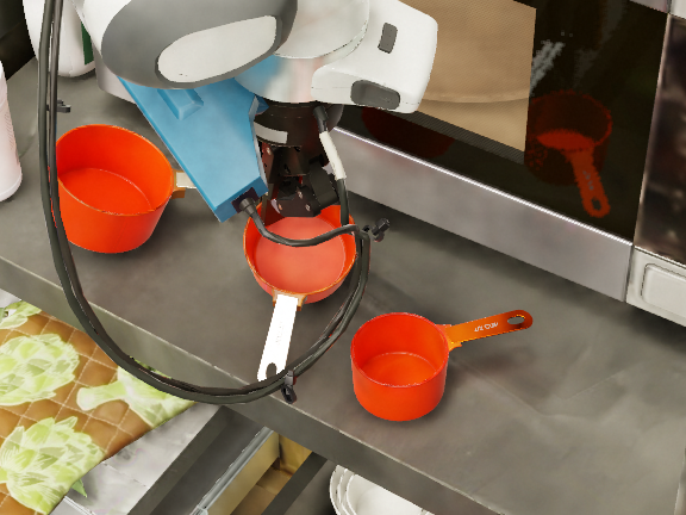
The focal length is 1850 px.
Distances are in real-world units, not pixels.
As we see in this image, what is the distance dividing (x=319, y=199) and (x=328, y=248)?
11.0 cm

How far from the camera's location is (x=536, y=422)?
1.220 meters

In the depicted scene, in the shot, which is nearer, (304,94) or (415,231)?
(304,94)

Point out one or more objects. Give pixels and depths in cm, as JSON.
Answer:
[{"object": "red measuring cup", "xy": [410, 373], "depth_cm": 124.5}]

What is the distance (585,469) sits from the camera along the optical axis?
1.194 meters

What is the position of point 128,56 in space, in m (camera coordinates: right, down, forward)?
(-0.116, -0.108, 0.995)

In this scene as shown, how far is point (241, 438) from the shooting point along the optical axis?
1.337 m

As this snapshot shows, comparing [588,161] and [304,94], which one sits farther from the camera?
[588,161]

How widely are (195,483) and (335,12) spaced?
0.400 metres

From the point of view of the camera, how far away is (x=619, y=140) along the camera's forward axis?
1.165m

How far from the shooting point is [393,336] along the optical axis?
1.248m

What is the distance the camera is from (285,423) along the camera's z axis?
1.251 meters

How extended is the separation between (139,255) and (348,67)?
0.301 metres

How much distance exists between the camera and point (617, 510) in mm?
1172

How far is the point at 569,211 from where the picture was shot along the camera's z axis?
4.042ft

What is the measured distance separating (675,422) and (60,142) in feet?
1.545

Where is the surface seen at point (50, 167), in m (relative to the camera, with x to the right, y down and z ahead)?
(-0.160, -0.049, 1.009)

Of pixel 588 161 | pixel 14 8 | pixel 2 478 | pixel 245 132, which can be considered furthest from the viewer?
pixel 14 8
